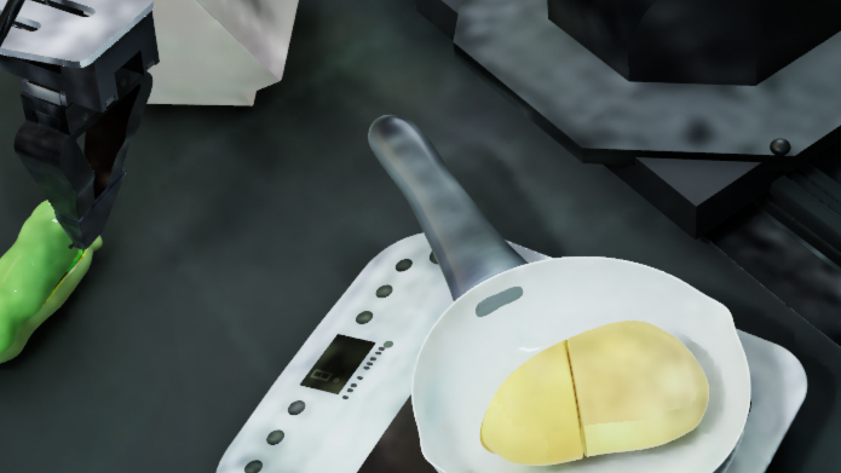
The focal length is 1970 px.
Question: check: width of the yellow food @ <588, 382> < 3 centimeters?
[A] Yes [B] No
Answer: B

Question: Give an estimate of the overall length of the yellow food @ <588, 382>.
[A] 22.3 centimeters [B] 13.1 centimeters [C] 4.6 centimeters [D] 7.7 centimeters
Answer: D

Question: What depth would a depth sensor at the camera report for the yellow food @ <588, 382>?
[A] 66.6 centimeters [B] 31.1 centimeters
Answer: A

